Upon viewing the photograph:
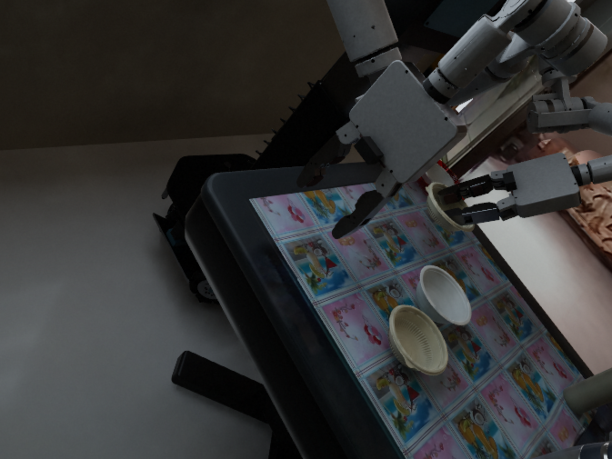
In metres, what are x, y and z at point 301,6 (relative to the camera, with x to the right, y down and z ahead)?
(-0.017, -0.820, 1.861)

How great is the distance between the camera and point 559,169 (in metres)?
1.150

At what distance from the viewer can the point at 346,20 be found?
2.899 feet

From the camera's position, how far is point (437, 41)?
3.984ft

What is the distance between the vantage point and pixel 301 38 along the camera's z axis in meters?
2.029

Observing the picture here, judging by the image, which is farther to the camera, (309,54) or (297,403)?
(309,54)

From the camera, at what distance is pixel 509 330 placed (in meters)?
1.335

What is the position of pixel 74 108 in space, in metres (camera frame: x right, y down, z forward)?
(-0.753, -0.393, 1.626)

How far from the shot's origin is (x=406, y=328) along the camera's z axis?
1077mm

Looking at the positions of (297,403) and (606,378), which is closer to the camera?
(297,403)

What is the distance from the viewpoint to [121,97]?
5.616ft

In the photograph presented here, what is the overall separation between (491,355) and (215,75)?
4.469 feet

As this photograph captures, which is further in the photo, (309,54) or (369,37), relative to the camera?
(309,54)

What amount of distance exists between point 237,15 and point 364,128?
3.576 feet

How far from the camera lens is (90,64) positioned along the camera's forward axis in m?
1.513

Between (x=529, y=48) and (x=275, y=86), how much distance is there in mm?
1631

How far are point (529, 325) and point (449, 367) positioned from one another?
438 mm

